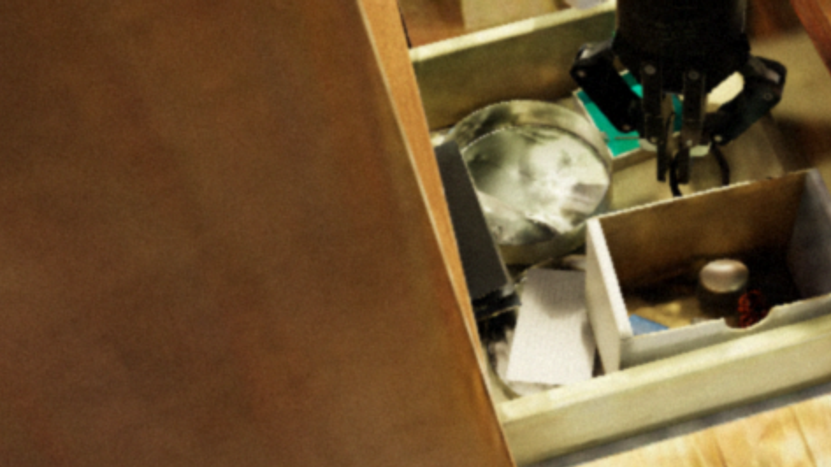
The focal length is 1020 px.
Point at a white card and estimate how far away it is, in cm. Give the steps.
Location: (554, 306)
Edges: (516, 322), (591, 331)
Size in pixels = √((591 - 516)² + (331 - 322)²) = 76 px
Physical size ≈ 4.9 cm
Distance from the camera = focal length · physical size / size in pixels = 1020 · 4.9 / 76 = 65.8 cm
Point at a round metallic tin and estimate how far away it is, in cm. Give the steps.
Location: (715, 290)
Edges: (718, 310), (727, 259)
Size in pixels = √((727 - 718)² + (310 - 259)²) = 52 px
Physical size ≈ 3.3 cm
Distance from the camera = focal length · physical size / size in pixels = 1020 · 3.3 / 52 = 64.7 cm
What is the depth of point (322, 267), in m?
0.360
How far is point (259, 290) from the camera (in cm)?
36.2
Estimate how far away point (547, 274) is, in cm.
67.9
